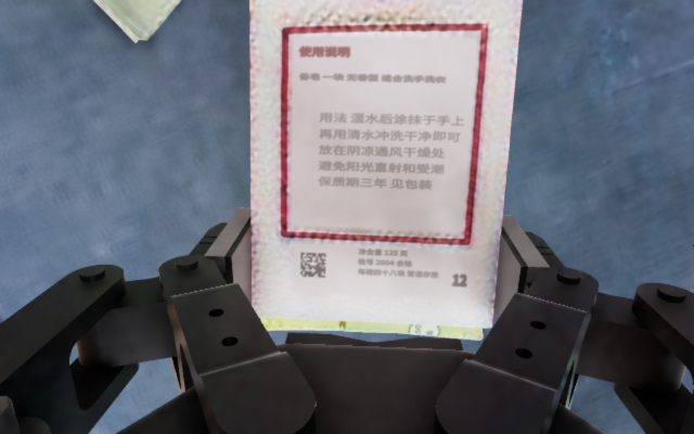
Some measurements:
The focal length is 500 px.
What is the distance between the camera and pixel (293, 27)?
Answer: 12.5 cm
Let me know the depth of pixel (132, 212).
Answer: 28.6 cm
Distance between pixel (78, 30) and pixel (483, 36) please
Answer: 23.6 cm
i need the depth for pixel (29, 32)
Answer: 27.2 cm
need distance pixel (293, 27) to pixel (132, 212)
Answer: 19.8 cm
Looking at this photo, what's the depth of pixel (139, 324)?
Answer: 10.7 cm
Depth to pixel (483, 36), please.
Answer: 12.4 cm
